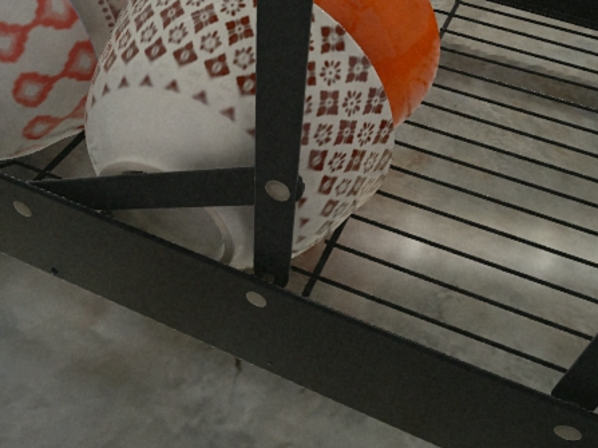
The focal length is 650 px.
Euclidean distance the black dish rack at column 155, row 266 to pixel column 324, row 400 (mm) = 83
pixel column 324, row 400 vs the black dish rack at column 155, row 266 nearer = black dish rack at column 155, row 266
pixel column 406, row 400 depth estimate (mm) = 201
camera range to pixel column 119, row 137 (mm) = 201
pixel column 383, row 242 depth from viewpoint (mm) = 295
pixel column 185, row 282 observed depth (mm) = 209
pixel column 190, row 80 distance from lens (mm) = 188
